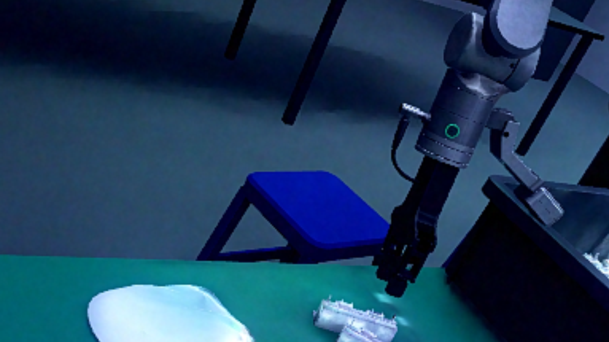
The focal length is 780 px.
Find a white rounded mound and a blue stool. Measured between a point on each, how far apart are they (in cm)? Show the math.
White rounded mound: at (148, 328), depth ≈ 71.0 cm
Blue stool: at (315, 229), depth ≈ 165.4 cm
Offset in the image plane ≈ 21.3 cm
Depth offset = 165.4 - 71.0 = 94.4 cm
Straight-line distance = sqrt(offset in the image plane^2 + depth offset^2) = sqrt(21.3^2 + 94.4^2) = 96.8 cm
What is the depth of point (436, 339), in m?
0.90
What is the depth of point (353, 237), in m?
1.69
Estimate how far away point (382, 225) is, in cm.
179.3
